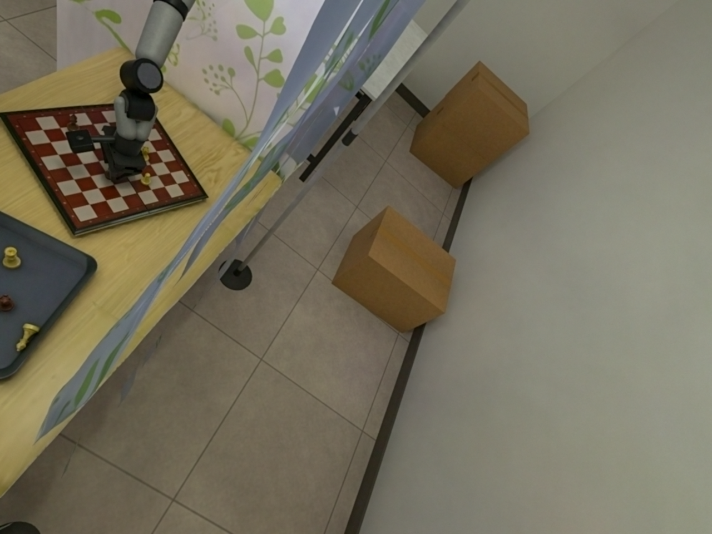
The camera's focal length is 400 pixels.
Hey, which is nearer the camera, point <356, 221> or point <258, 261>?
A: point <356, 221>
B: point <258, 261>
B
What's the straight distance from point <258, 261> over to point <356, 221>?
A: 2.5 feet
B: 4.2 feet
A
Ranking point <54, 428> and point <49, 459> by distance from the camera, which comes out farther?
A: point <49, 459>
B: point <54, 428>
A
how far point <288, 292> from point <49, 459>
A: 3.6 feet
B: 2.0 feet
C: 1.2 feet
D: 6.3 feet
A
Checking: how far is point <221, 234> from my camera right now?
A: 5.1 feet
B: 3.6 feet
B
